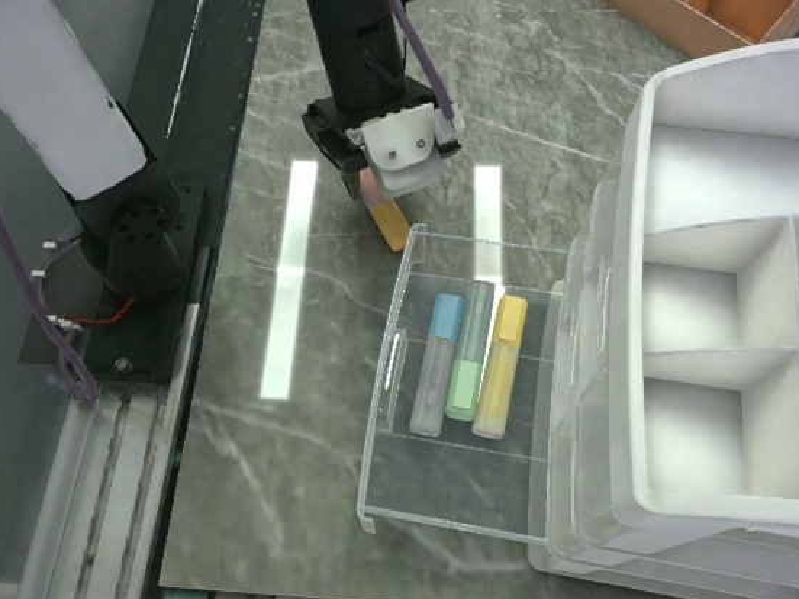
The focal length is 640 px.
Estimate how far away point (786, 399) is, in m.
0.255
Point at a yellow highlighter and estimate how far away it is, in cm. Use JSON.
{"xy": [493, 383], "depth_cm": 48.7}
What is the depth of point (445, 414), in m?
0.488
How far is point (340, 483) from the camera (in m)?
0.490
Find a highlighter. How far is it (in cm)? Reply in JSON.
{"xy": [467, 337], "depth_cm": 50.3}
